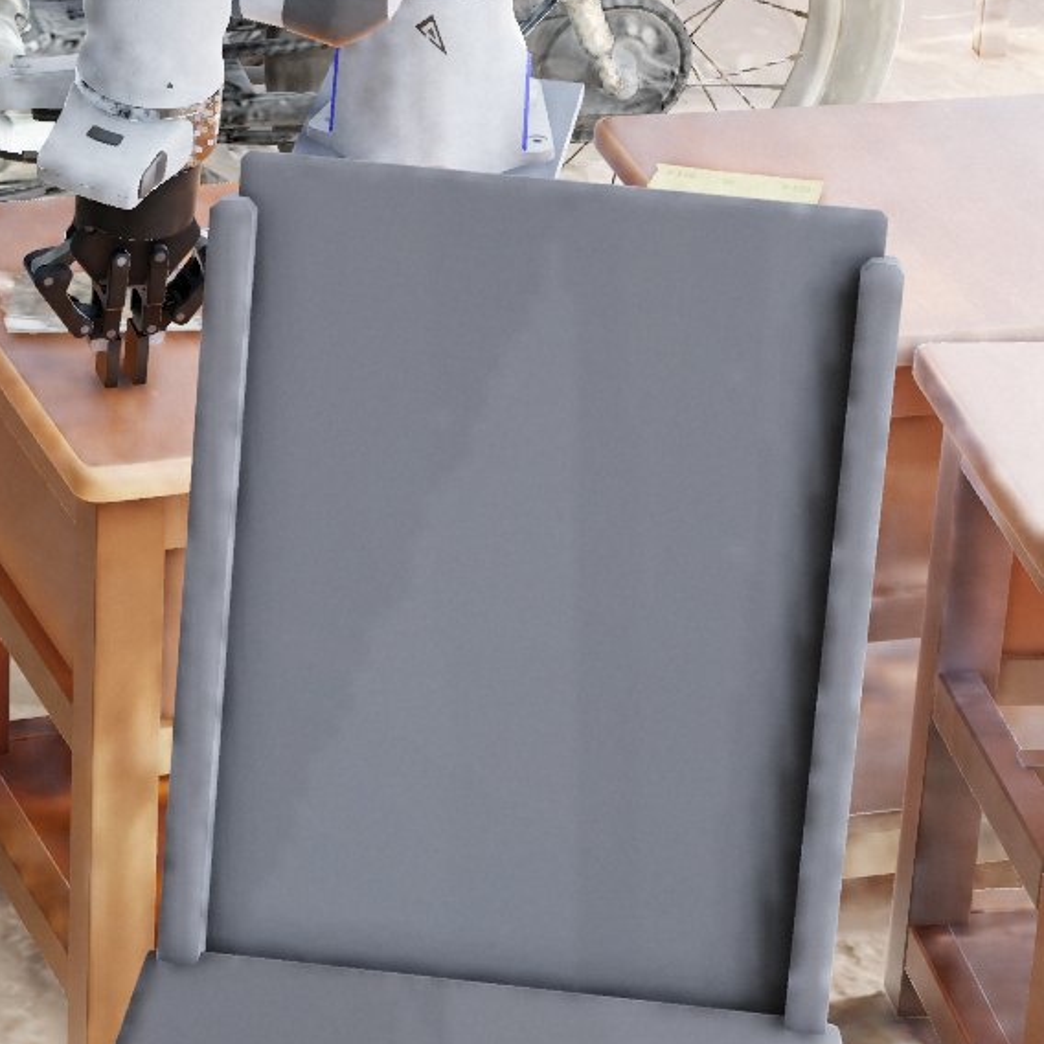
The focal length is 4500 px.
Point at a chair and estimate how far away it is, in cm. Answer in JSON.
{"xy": [578, 442], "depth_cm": 230.1}
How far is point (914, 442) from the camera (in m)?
3.034
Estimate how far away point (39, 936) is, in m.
3.012
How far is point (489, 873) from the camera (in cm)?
235.7
